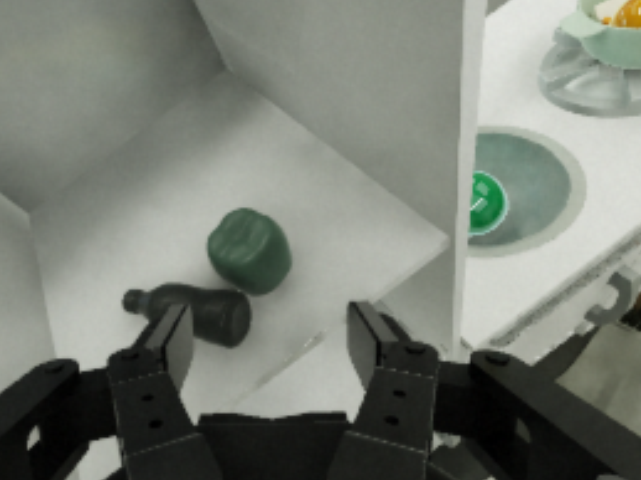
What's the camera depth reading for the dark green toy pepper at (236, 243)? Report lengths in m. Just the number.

0.209

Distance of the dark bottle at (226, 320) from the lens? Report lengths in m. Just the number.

0.196

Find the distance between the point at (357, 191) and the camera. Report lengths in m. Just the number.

0.259

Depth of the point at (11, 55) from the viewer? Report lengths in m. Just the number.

0.269

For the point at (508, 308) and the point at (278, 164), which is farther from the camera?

point at (508, 308)

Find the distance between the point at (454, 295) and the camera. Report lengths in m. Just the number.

0.280

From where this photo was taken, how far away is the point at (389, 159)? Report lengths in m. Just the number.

0.226

